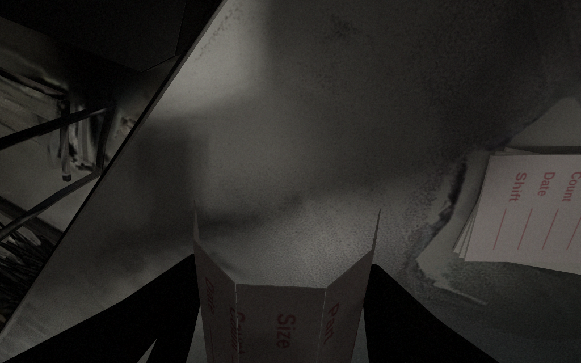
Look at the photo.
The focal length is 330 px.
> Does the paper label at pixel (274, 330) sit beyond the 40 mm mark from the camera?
Yes.
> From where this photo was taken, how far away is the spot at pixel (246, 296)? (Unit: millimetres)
67
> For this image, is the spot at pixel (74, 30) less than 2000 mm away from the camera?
Yes.
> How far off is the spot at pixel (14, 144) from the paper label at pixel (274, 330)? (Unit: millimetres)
846
